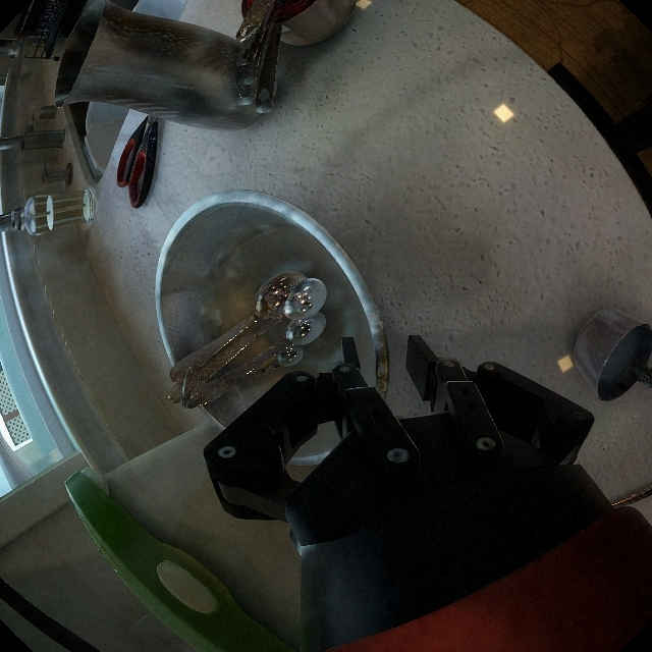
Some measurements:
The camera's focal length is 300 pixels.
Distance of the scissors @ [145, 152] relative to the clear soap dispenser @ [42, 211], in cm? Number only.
23.5
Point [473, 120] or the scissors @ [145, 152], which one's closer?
point [473, 120]
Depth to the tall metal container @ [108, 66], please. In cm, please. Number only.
8.9
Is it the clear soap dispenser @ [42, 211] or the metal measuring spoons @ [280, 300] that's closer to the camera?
metal measuring spoons
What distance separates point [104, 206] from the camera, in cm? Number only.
37.5
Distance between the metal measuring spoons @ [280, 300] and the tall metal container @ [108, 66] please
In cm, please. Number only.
19.9
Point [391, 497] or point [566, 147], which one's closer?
point [391, 497]
